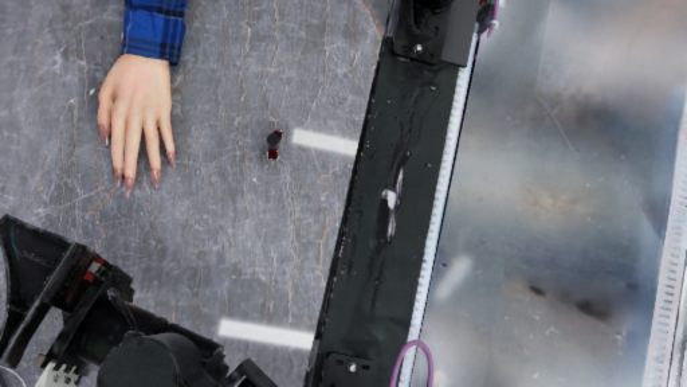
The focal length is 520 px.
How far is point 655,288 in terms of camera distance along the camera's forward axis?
76.0 centimetres

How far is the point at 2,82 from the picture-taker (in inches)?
25.81

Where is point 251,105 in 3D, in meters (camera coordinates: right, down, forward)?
(-0.123, -0.118, 0.698)

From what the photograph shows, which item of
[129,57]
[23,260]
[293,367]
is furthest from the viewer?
[293,367]

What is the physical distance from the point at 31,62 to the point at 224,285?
1.231 feet

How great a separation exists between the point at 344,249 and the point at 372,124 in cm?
17.6

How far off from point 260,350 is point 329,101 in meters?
0.343

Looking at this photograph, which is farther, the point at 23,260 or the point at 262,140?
the point at 262,140

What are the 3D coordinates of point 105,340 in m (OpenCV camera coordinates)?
(-0.191, 0.118, 0.418)

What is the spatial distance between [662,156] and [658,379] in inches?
12.81

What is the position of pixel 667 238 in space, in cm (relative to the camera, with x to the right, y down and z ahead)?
(48.0, 6.7, 77.1)

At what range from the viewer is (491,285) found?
72.5 cm

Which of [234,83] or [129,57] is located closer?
[129,57]

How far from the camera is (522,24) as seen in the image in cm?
75.8

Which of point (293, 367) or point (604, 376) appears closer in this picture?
point (293, 367)

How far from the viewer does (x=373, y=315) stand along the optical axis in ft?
2.295

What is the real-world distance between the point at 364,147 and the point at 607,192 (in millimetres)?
364

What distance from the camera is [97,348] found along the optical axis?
0.418m

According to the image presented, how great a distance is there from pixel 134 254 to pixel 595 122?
668mm

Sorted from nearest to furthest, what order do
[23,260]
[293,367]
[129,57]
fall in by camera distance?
[23,260] → [129,57] → [293,367]

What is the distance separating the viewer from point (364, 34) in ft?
2.386

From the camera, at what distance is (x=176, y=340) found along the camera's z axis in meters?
0.381

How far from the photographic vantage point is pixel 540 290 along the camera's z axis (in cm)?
73.4
